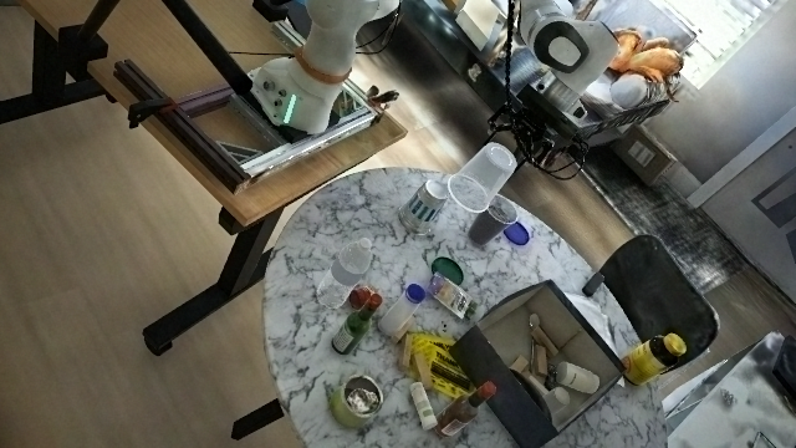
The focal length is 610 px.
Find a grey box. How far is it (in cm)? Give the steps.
Pixel: (494, 335)
Opposite edges: (491, 308), (580, 416)
Size in the image = √((580 − 491)² + (416 − 308)²) = 140 px
Actual size ≈ 29.8 cm
Distance = focal length × actual size / size in the image = 610 × 29.8 / 140 = 129.8 cm
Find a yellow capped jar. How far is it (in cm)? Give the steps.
Pixel: (656, 355)
Opposite edges: (639, 347), (656, 375)
Size in the image = √((656 − 639)² + (375 − 347)²) = 33 px
Actual size ≈ 7.8 cm
Distance = focal length × actual size / size in the image = 610 × 7.8 / 33 = 144.2 cm
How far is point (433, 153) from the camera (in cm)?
309.4
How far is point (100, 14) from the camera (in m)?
1.14
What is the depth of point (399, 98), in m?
3.27
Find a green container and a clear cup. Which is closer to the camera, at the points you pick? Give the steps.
Green container: at (348, 405), depth ≈ 108.3 cm
Clear cup: at (485, 187), depth ≈ 137.7 cm
Comparison: 108.3 < 137.7
Closer to the camera: green container
